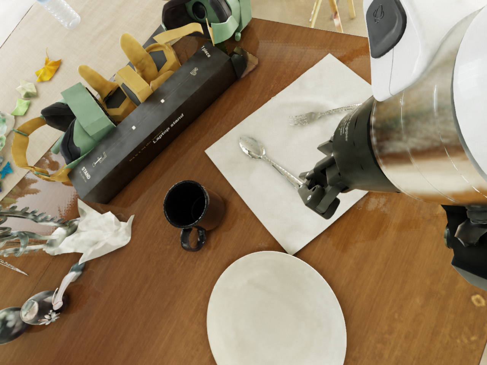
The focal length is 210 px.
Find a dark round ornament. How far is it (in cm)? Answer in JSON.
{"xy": [45, 299], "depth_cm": 42.8}
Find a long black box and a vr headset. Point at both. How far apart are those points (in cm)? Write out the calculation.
Long black box: at (139, 130), depth ≈ 45.6 cm
Vr headset: at (77, 125), depth ≈ 46.6 cm
Offset in the image plane ≈ 14.2 cm
Depth offset = 46.6 - 45.6 = 1.0 cm
Total distance = √(offset in the image plane² + depth offset²) = √(14.2² + 1.0²) = 14.2 cm
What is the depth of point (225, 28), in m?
0.428
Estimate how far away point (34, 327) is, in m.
0.471
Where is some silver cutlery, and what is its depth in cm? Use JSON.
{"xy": [250, 146], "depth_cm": 45.3}
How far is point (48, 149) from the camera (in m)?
0.607
